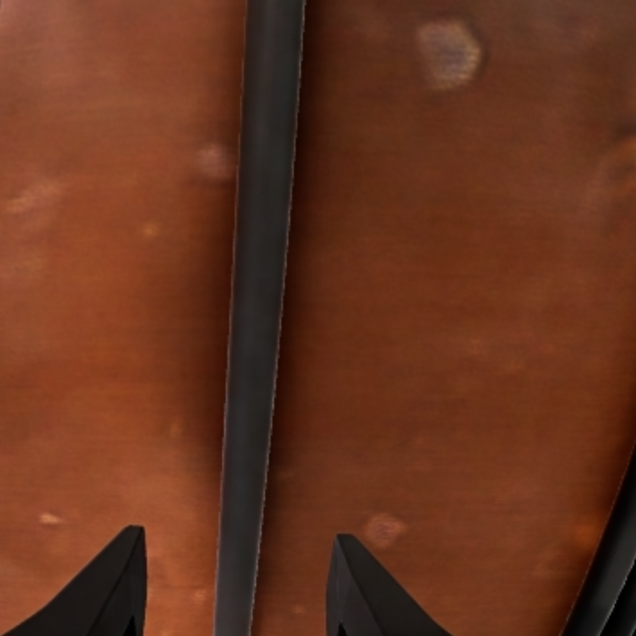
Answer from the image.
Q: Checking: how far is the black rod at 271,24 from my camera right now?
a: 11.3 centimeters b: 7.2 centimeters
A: a
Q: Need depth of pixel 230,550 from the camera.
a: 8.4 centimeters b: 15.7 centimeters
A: b
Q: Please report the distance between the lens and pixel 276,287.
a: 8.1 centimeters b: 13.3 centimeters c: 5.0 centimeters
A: b
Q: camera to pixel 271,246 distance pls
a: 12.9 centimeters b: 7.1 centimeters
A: a
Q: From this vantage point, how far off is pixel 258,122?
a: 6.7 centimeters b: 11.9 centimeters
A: b
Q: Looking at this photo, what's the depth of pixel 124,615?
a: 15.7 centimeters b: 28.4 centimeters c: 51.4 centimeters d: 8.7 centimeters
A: d
